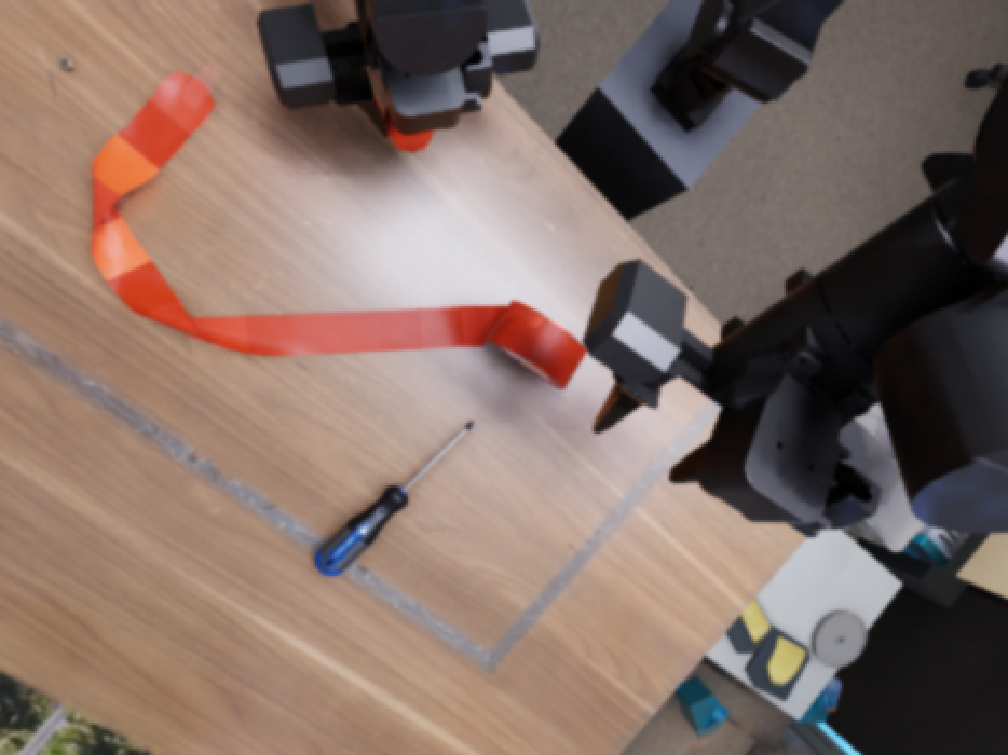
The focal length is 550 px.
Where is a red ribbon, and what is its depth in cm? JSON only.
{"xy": [162, 111], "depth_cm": 47.5}
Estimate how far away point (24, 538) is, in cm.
50.7
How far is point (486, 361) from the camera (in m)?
0.570
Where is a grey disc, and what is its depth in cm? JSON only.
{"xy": [845, 635], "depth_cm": 143.2}
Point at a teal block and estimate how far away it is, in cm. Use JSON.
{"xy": [709, 717], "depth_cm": 165.4}
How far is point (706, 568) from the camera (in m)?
0.667
